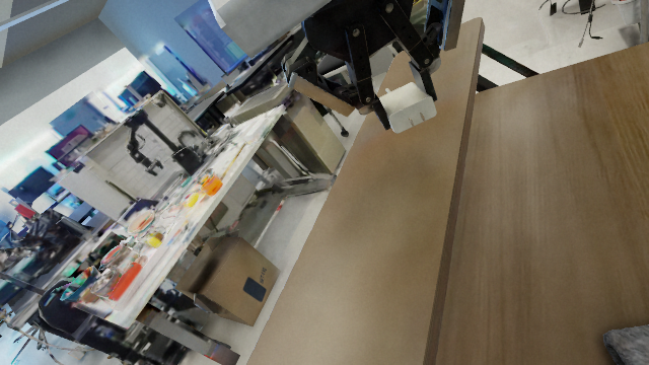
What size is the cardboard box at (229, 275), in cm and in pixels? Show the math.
Actual span: about 42.8 cm
Opposite edges: (198, 254), (265, 301)
Span in the image = sqrt((265 - 198)^2 + (301 - 254)^2) = 82 px
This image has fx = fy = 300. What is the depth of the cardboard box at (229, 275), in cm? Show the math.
Distance = focal length * actual span / span in the image = 300 * 42.8 / 82 = 156.6 cm
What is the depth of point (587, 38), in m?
1.577
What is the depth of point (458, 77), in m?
0.375
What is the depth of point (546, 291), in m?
0.281
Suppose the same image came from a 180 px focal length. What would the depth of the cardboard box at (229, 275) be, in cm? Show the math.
Distance = focal length * actual span / span in the image = 180 * 42.8 / 82 = 94.0 cm
